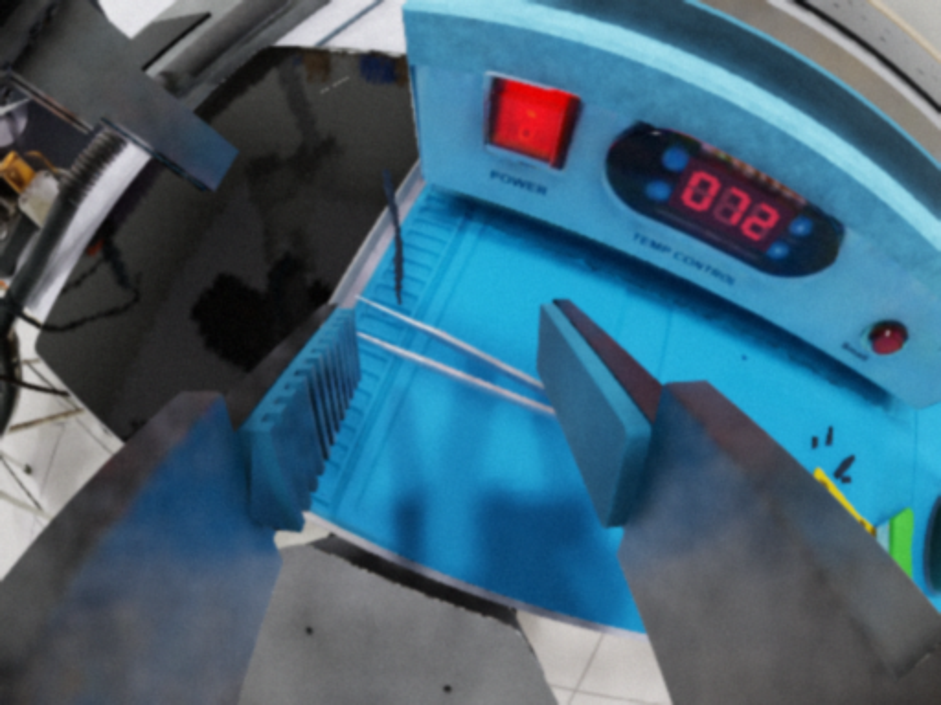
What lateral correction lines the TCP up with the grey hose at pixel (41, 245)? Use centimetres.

I'd say 23 centimeters to the left.

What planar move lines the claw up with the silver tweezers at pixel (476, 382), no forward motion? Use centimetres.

About 1 centimeter to the right and 3 centimeters down.

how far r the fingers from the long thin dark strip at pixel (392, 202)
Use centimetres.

Something like 9 centimeters.

